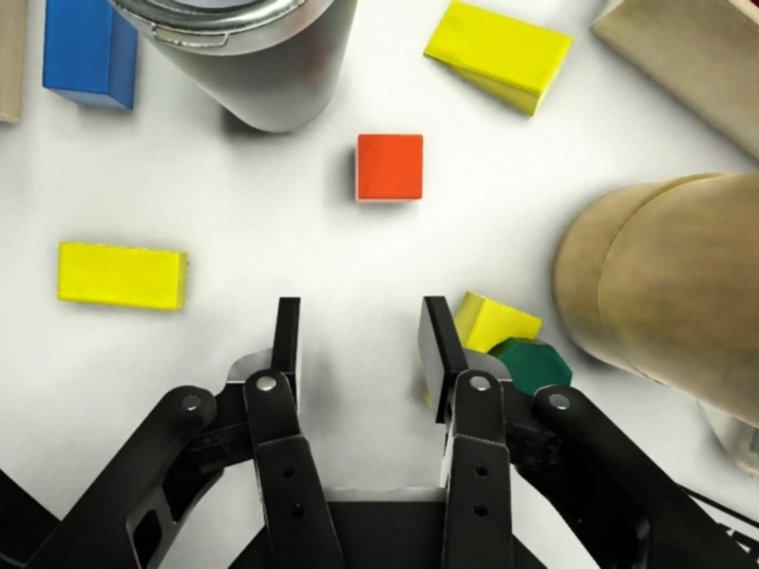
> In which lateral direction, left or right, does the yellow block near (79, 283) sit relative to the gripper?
My answer: left.
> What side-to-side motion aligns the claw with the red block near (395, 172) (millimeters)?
19 millimeters right to line up with the red block near (395, 172).
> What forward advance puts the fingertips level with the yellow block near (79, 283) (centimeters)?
The yellow block near (79, 283): 6.4 centimeters.
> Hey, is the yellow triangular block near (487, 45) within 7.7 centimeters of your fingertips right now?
no
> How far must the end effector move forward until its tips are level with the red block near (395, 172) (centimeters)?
Approximately 7.3 centimeters.
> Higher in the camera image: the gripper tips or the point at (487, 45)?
The point at (487, 45) is higher in the camera image.
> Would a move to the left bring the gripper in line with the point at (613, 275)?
no
